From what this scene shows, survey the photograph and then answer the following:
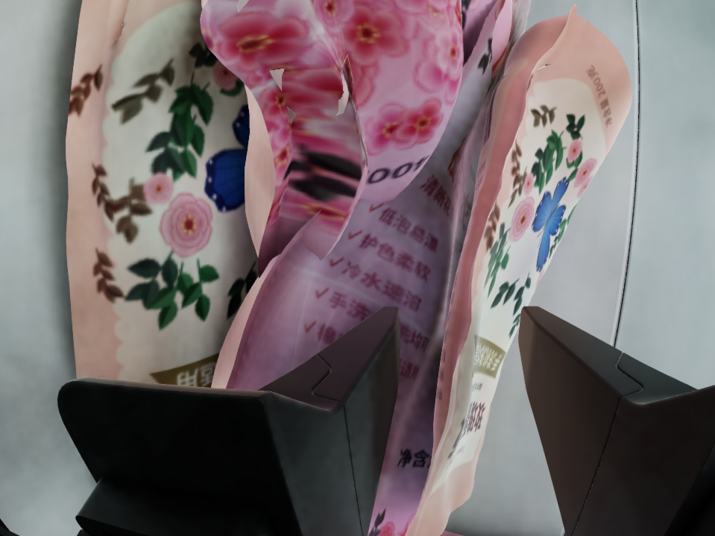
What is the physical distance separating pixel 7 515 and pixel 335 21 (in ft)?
0.442

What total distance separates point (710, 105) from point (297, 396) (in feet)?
0.944

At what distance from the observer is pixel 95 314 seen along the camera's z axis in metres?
0.092

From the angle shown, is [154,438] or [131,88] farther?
[131,88]

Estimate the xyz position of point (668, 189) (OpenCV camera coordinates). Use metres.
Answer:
(0.179, -0.050, 0.212)

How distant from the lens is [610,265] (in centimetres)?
22.7

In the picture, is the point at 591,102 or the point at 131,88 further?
the point at 591,102

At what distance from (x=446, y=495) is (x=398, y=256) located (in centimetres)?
7.7

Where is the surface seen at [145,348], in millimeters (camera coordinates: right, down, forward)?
(-52, 18, 99)

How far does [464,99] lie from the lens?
10.4 centimetres

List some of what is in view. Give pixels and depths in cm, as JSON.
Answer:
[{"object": "peach pouch", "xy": [581, 79], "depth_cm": 11.2}]

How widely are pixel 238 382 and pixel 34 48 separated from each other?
0.317 ft

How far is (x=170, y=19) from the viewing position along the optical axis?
0.079 metres

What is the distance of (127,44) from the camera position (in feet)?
0.259

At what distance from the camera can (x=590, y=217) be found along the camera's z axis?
0.774 feet

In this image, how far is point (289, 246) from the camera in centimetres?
10.1

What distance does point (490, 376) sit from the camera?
0.152m

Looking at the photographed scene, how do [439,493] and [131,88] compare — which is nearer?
[131,88]
